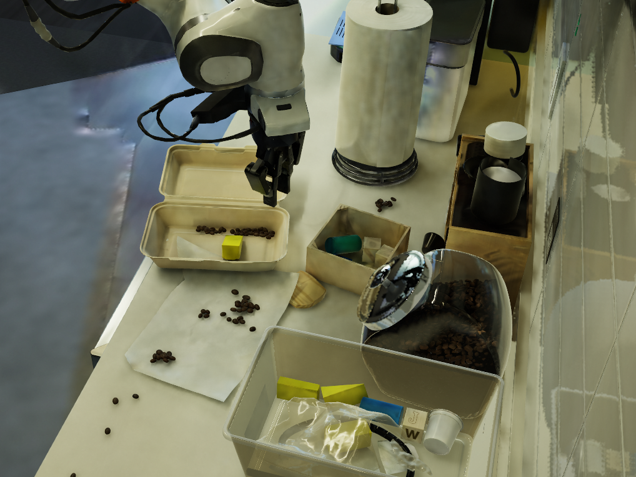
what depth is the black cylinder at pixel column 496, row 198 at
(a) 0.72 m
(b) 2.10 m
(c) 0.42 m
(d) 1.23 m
d
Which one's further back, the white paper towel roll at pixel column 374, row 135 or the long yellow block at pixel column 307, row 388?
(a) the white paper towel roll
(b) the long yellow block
a
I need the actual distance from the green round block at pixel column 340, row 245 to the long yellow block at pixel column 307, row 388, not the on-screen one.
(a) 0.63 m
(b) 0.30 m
b
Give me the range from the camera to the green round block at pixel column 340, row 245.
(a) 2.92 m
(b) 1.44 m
b
